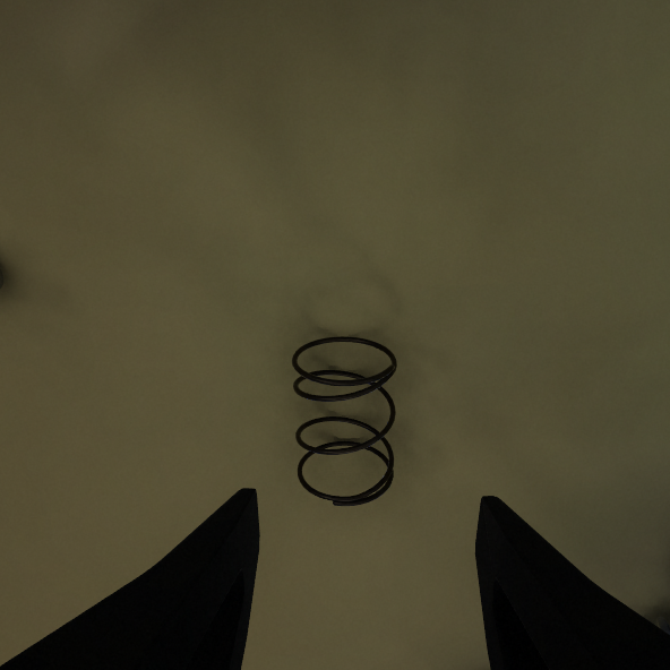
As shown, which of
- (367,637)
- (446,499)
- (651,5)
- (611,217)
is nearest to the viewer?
(651,5)

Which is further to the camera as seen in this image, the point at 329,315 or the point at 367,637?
the point at 367,637

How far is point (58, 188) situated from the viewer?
154 millimetres

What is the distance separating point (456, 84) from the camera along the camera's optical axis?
0.14m

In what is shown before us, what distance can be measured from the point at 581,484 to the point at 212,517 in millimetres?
136

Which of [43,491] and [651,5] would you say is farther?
[43,491]

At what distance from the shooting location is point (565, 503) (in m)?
0.19

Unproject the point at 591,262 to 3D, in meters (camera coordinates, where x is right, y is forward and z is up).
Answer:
(0.069, 0.156, 0.020)

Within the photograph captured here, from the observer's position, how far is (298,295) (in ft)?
0.54

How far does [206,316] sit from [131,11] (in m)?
0.08

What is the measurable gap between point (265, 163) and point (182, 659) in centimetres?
11.4

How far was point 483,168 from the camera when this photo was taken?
5.77 inches

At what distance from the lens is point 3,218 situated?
0.520 feet

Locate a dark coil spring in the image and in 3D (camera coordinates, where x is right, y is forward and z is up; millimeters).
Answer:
[389, 471], at (15, 164, -38)

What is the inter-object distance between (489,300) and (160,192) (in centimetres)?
9.5

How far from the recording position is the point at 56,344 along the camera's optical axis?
6.87 inches

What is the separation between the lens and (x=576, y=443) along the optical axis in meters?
0.18

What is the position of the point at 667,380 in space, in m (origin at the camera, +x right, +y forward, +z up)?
(0.097, 0.170, -0.013)
